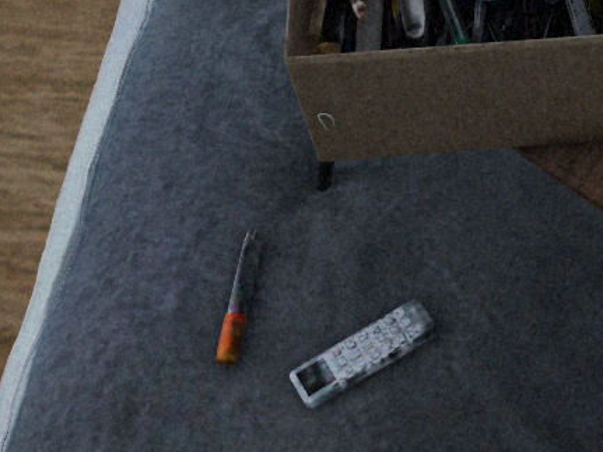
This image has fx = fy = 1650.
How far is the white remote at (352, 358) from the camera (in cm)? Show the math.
Actual size ≈ 14.0 cm
Edge pixels: (298, 391), (429, 314)
Size in pixels = √((429 − 298)² + (391 − 314)²) = 152 px
Distance from the camera = focal length × actual size ÷ size in pixels = 1650 × 14.0 ÷ 152 = 152.0 cm
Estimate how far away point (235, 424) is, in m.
1.516
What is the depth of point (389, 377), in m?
1.512
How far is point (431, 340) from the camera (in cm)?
153.2
